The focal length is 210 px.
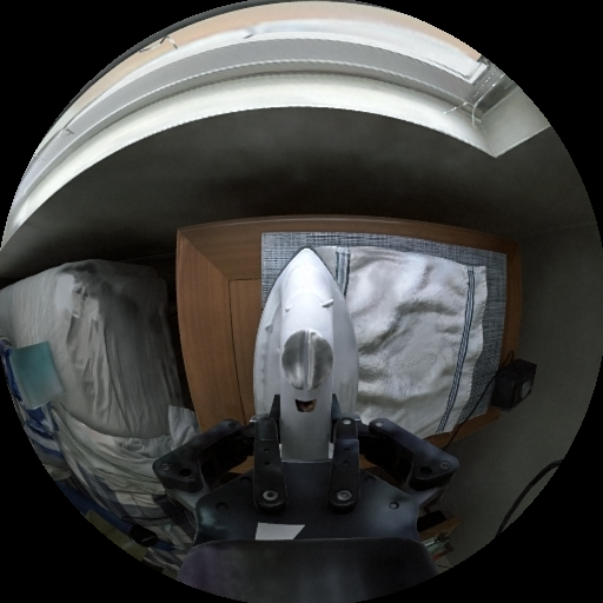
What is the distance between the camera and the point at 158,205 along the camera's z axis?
320mm

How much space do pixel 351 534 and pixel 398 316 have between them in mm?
249

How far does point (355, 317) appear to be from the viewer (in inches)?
10.10

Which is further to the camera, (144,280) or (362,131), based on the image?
(144,280)

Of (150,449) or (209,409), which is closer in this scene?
(209,409)

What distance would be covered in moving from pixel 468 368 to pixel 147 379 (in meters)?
0.712

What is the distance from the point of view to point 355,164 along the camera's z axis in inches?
9.69

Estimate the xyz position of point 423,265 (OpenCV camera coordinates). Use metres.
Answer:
(0.164, -0.048, 0.249)

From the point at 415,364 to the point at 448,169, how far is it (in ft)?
0.968

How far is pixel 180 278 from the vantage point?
256mm

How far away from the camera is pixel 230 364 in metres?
0.265

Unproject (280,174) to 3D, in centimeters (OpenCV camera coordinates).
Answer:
(-3.1, -19.3, 28.0)

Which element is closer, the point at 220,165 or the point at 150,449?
the point at 220,165

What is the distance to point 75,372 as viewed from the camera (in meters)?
0.243

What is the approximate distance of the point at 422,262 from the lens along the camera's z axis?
24.9cm

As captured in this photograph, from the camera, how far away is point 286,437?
4.40 inches

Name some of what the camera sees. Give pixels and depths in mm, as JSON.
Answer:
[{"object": "black alarm clock", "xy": [515, 377], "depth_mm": 225}]

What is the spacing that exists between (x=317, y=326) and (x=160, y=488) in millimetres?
623
